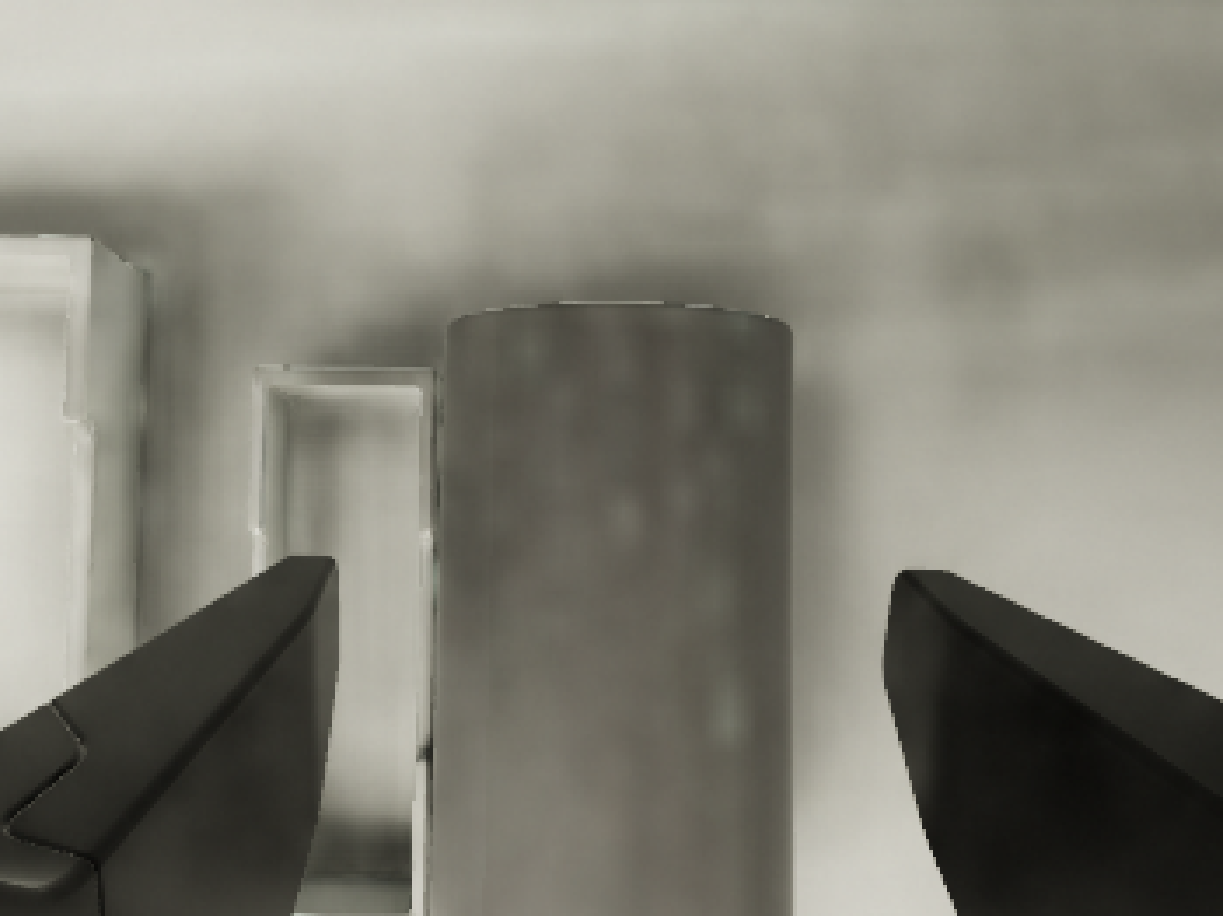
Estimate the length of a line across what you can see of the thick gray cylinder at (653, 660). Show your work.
Real size ≈ 3.1 cm
Edges: (436, 660), (792, 660)
Size in pixels = 792 - 436 = 356 px
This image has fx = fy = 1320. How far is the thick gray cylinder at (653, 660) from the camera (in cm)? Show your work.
Distance from the camera = focal length * real size / size in pixels = 1320 * 3.1 / 356 = 11.5 cm
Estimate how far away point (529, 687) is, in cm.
10.9
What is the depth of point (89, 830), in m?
0.062
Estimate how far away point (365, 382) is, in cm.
12.9
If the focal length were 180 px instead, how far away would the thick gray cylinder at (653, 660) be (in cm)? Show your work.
Distance from the camera = focal length * real size / size in pixels = 180 * 3.1 / 356 = 1.6 cm
